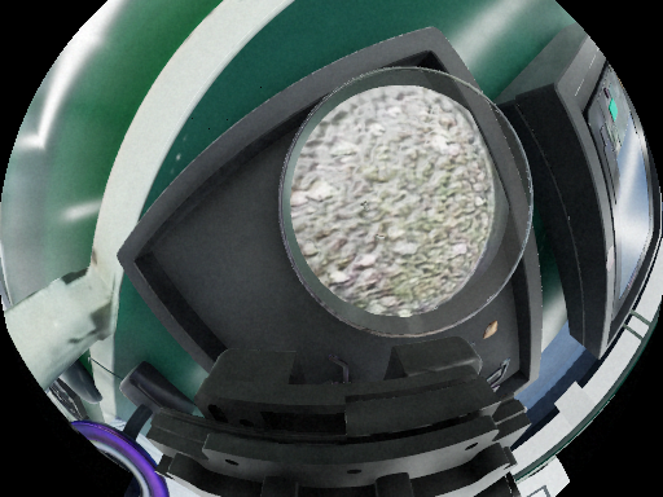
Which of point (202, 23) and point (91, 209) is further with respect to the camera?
point (91, 209)

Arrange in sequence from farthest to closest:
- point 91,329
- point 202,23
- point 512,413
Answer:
point 91,329 → point 202,23 → point 512,413

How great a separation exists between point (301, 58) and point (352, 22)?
42 millimetres

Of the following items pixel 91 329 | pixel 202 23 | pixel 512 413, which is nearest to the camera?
pixel 512 413

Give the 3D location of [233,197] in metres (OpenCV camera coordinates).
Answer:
(-0.050, -0.026, 0.108)

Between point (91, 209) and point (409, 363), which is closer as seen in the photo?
point (409, 363)

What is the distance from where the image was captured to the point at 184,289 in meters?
0.12

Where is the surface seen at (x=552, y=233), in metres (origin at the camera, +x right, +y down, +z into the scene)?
(0.170, -0.011, 0.119)

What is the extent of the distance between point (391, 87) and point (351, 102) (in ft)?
0.06

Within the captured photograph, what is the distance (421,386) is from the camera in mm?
35

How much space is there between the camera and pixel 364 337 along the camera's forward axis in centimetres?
13.3

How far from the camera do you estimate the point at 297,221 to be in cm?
9.4

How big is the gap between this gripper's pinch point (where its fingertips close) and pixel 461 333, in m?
0.09

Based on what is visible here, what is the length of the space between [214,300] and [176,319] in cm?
2.7

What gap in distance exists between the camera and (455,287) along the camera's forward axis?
0.10m

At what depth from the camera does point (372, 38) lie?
0.307ft

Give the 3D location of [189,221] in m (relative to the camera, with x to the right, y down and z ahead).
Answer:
(-0.079, -0.015, 0.111)

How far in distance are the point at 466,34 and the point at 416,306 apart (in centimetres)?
18.2

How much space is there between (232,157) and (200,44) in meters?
0.10

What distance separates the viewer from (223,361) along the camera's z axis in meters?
0.04

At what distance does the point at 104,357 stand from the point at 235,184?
0.30 m

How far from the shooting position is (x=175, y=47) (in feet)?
0.30

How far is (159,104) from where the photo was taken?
0.10 metres

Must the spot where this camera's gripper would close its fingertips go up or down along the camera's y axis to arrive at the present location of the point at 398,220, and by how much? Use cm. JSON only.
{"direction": "up", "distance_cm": 10.6}

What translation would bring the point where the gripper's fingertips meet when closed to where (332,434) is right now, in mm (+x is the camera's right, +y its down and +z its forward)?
(-8, -60, -108)

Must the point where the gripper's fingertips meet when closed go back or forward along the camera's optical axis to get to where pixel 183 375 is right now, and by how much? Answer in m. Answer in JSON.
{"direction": "forward", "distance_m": 0.026}

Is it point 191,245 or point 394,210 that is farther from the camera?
point 191,245
